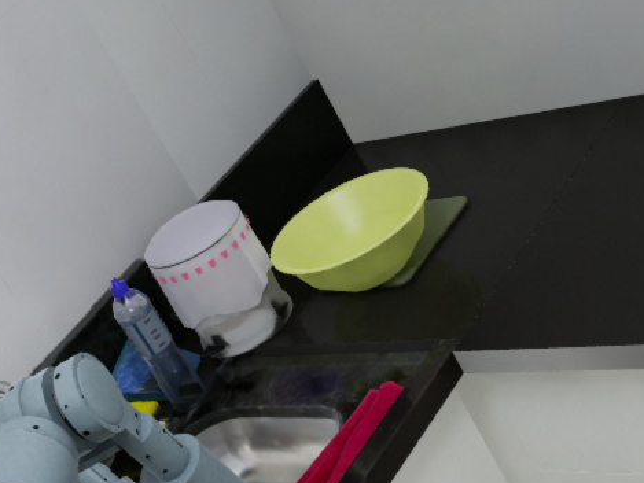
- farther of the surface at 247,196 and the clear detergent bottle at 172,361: The surface at 247,196.
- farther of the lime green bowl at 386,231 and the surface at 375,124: The surface at 375,124.
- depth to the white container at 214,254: 2.25 meters.
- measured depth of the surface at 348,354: 2.20 meters.
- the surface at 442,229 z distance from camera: 2.33 meters.
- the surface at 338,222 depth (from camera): 2.41 meters.
